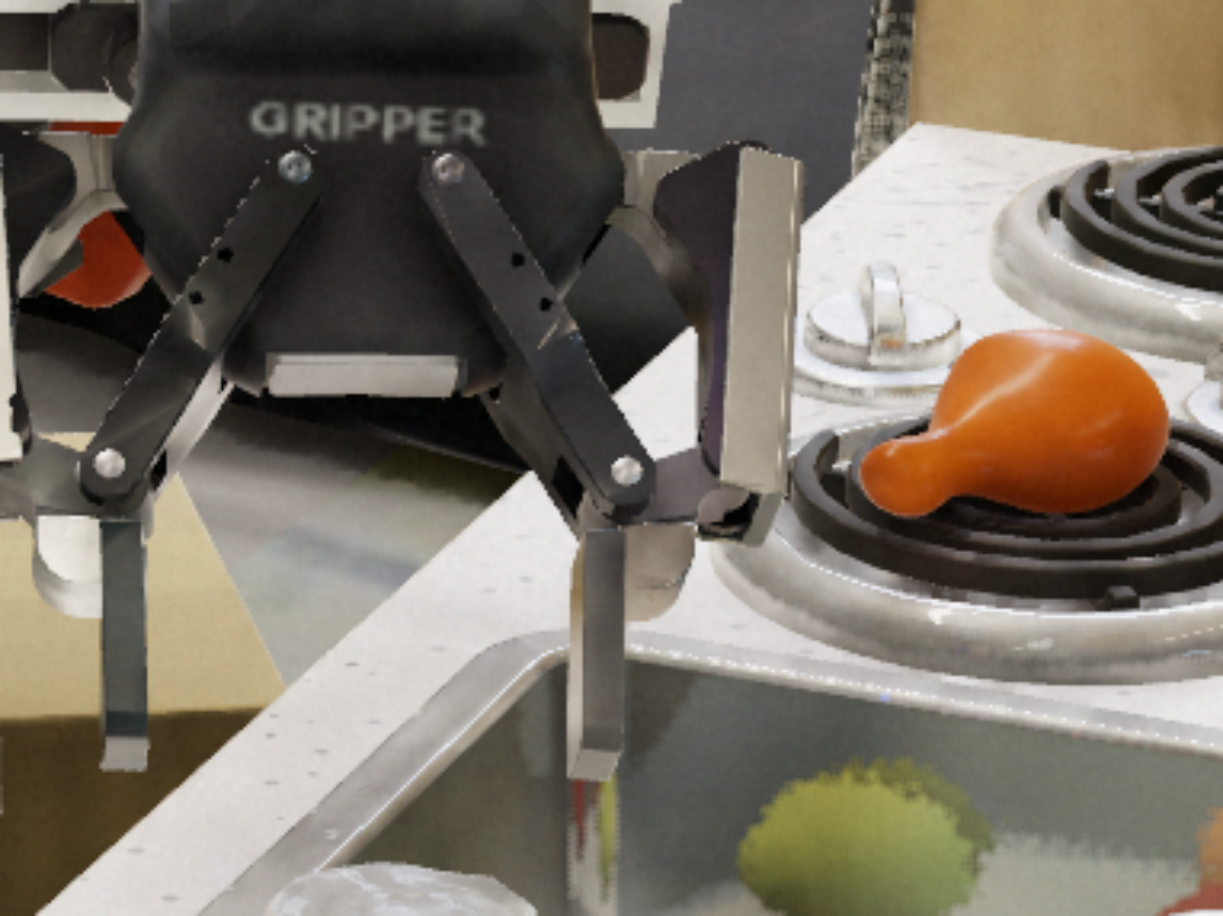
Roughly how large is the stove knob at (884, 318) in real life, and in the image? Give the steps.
Physical size: about 3.5 cm
Edges: (803, 318), (960, 318)
Size in the image = 960 - 803 = 157 px
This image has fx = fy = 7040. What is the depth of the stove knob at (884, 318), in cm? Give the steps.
Distance from the camera = focal length * physical size / size in the image = 7040 * 3.5 / 157 = 156.9 cm
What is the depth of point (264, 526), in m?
3.043
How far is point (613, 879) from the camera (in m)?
1.403
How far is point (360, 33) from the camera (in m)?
1.133
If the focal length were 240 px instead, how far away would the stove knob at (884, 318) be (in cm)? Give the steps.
Distance from the camera = focal length * physical size / size in the image = 240 * 3.5 / 157 = 5.4 cm
